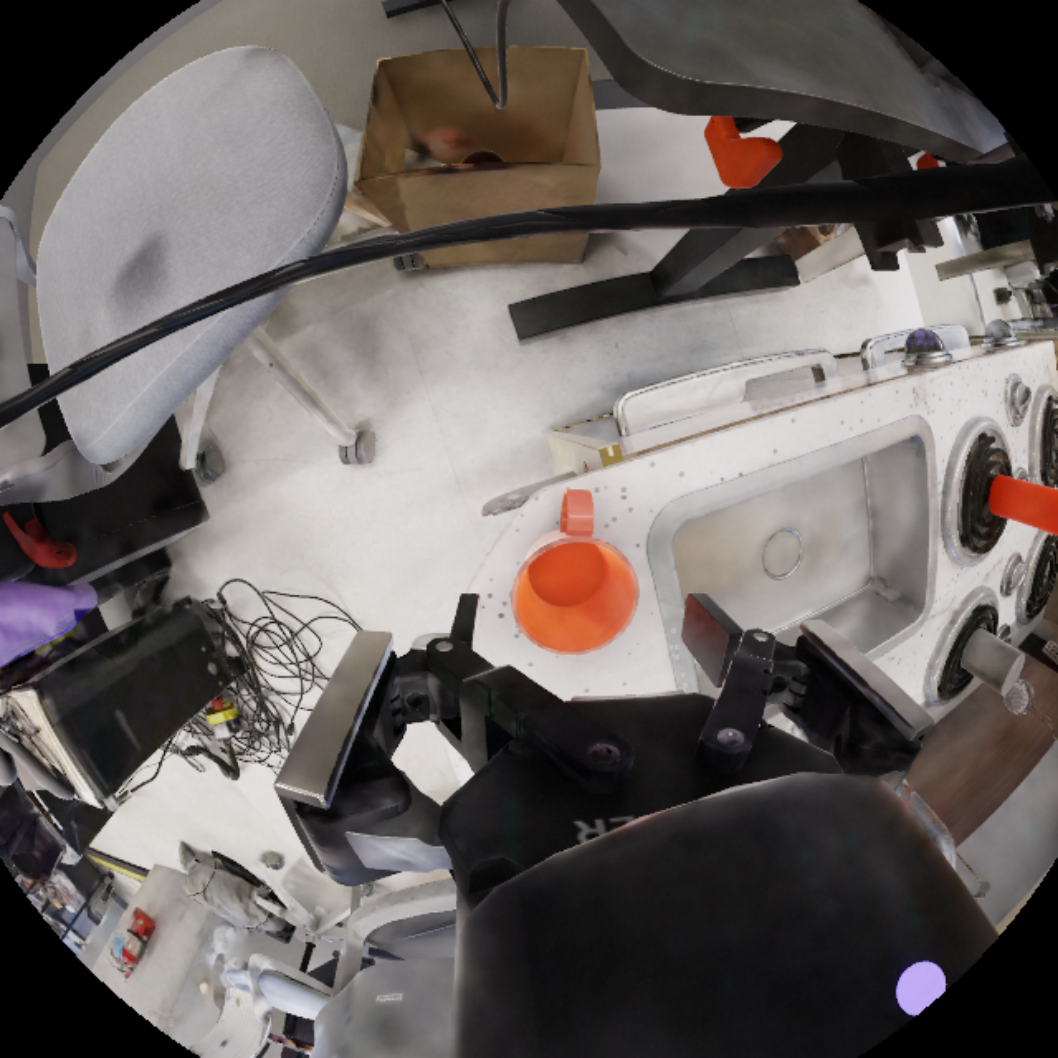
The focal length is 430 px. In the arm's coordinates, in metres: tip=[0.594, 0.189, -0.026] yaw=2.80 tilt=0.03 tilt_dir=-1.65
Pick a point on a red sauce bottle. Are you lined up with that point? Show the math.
Red sauce bottle: pixel (1014, 500)
Going straight down, the gripper lands at: (566, 557)
Gap right in the picture ≈ 0.360 m
Gap up in the picture ≈ 0.055 m
Picture right, in the arm's axes = (cos(yaw), sin(yaw)) = (cos(2.80), sin(2.80)) = (-0.942, 0.335)
Picture up, in the arm's axes = (-sin(yaw), cos(yaw)) = (-0.335, -0.942)
Move = gap right × picture right + gap up × picture up = 0.360 × (-0.942, 0.335) + 0.055 × (-0.335, -0.942) = (-0.358, 0.069) m
Goal = tip + move = (0.594, 0.189) + (-0.358, 0.069) = (0.236, 0.258) m
Length of the move = √((-0.358)² + 0.069²) = 0.365 m
Lined up (within 0.02 m)? 0.365 ≥ 0.02, so no
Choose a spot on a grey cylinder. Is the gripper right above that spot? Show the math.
Grey cylinder: pixel (984, 657)
Going straight down, the gripper lands at: (566, 557)
Gap right in the picture ≈ 0.396 m
Gap up in the picture ≈ -0.090 m
Picture right, in the arm's axes = (cos(yaw), sin(yaw)) = (cos(2.80), sin(2.80)) = (-0.942, 0.335)
Picture up, in the arm's axes = (-sin(yaw), cos(yaw)) = (-0.335, -0.942)
Move = gap right × picture right + gap up × picture up = 0.396 × (-0.942, 0.335) + (-0.090) × (-0.335, -0.942) = (-0.343, 0.217) m
Goal = tip + move = (0.594, 0.189) + (-0.343, 0.217) = (0.251, 0.406) m
Length of the move = √((-0.343)² + 0.217²) = 0.406 m
Lined up (within 0.02 m)? 0.406 ≥ 0.02, so no
